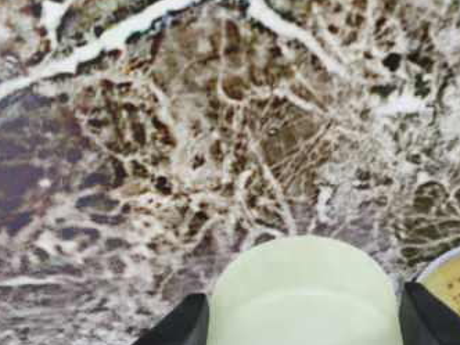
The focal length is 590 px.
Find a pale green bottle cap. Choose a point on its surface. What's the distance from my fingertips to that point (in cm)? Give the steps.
Where the fingertips would meet: pixel (304, 325), depth ≈ 9.9 cm
Pale green bottle cap: pixel (265, 341), depth ≈ 8.2 cm
Forward = object depth - fingertip depth = 8.2 - 9.9 = -1.7 cm
Right of the fingertips ≈ -0.6 cm
Down from the fingertips ≈ 0.0 cm
Total distance = √(forward² + right² + down²) = √((-1.7)² + (-0.6)² + 0.0²) = 1.8 cm
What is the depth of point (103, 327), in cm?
25.9
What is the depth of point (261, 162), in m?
0.212
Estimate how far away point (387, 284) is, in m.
0.089
